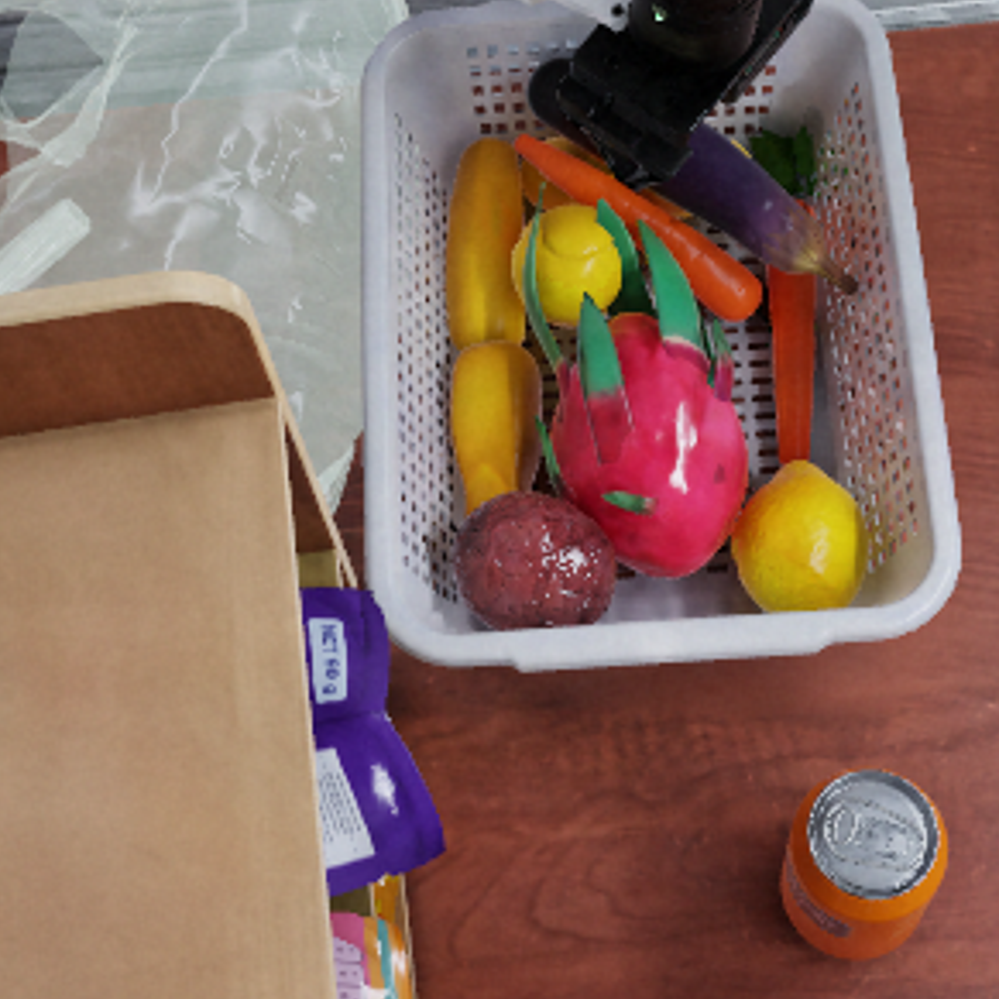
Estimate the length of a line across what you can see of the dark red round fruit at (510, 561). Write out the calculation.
True size ~ 7.5 cm
Edge pixels: (453, 565), (614, 554)
Size in pixels = sqrt((614 - 453)**2 + (565 - 554)**2) = 161 px
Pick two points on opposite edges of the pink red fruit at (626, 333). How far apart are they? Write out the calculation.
True size ~ 19.0 cm
Edge pixels: (607, 202), (662, 576)
Size in pixels = sqrt((662 - 607)**2 + (576 - 202)**2) = 378 px
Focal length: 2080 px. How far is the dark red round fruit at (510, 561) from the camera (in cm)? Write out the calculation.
Distance from the camera = focal length * true size / size in pixels = 2080 * 7.5 / 161 = 96.9 cm
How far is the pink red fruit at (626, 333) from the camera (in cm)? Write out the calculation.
Distance from the camera = focal length * true size / size in pixels = 2080 * 19.0 / 378 = 104.6 cm
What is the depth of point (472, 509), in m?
1.03
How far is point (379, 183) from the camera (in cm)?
102.7
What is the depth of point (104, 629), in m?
0.71
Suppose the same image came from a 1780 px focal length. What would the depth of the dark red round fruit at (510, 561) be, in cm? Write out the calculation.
Distance from the camera = focal length * true size / size in pixels = 1780 * 7.5 / 161 = 82.9 cm
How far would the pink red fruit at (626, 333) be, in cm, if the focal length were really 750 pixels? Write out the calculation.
Distance from the camera = focal length * true size / size in pixels = 750 * 19.0 / 378 = 37.7 cm
